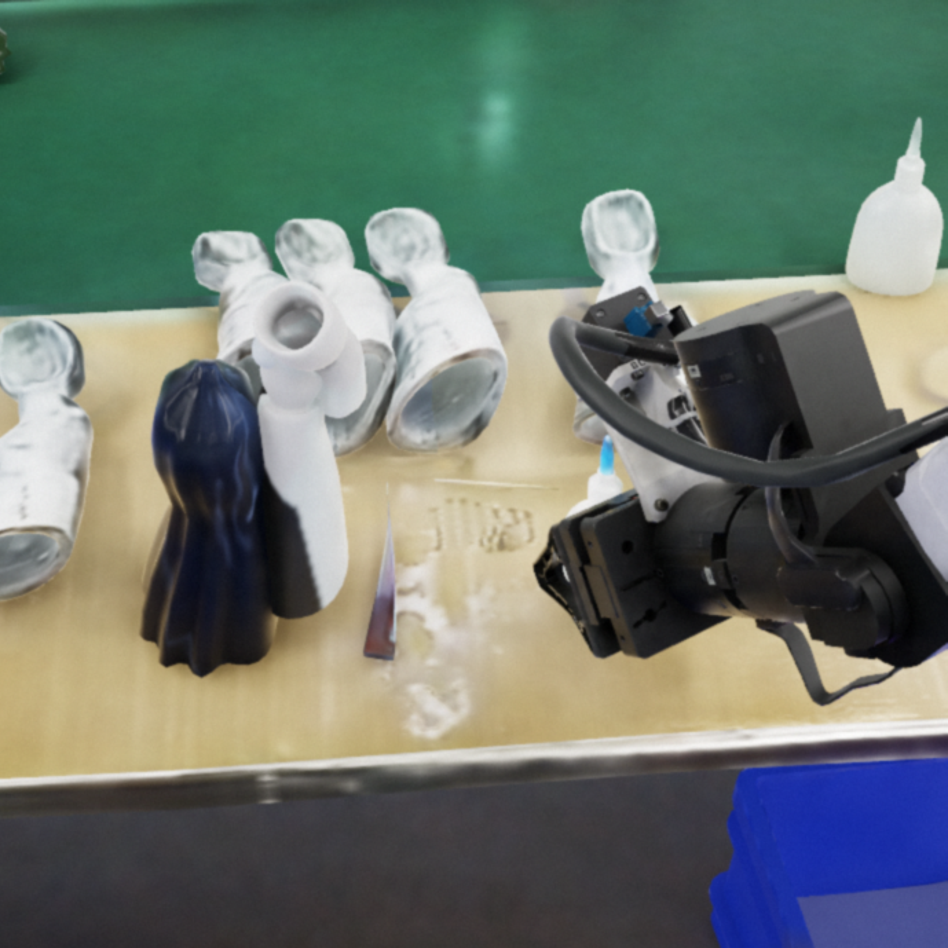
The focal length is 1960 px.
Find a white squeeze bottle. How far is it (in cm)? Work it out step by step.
Position in the image: (889, 223)
Endpoints: (885, 294), (913, 155)
Apparent span = √((913 - 885)² + (294 - 155)²) = 142 px
Physical span ≈ 8.3 cm
Distance = focal length × physical span / apparent span = 1960 × 8.3 / 142 = 114.6 cm
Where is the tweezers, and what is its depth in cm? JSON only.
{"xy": [376, 637], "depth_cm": 93.6}
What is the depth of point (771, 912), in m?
1.488
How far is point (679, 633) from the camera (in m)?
0.835
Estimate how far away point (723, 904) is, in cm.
164.2
